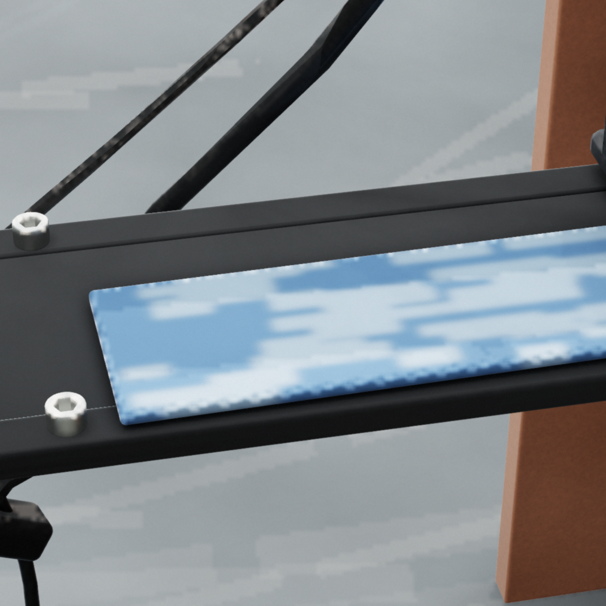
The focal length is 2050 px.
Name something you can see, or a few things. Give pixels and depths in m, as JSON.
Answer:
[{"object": "flat blue patterned rectangle", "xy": [574, 274], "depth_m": 0.458}]

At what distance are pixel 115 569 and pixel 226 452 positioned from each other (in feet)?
0.486

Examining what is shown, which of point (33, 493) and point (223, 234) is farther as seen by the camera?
point (33, 493)

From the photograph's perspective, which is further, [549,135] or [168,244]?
[549,135]

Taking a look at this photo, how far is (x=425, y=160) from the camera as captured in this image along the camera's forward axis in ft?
6.191

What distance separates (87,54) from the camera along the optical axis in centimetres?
204.1

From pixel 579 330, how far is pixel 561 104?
2.494 ft

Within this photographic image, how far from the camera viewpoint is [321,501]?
4.936 feet

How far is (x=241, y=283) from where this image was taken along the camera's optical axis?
1.492ft

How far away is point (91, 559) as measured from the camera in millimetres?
1453

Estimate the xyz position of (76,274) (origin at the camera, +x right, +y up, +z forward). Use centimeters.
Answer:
(-5.1, 0.6, 46.4)

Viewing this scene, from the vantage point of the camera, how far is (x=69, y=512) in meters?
1.493

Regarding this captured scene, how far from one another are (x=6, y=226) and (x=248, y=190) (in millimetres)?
219

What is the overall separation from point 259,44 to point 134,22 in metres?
0.135

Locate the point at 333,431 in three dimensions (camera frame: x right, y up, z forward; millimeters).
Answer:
(6, -27, 427)

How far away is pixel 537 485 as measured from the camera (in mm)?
1359

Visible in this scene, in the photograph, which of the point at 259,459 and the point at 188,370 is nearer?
the point at 188,370

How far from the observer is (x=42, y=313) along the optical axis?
452 millimetres
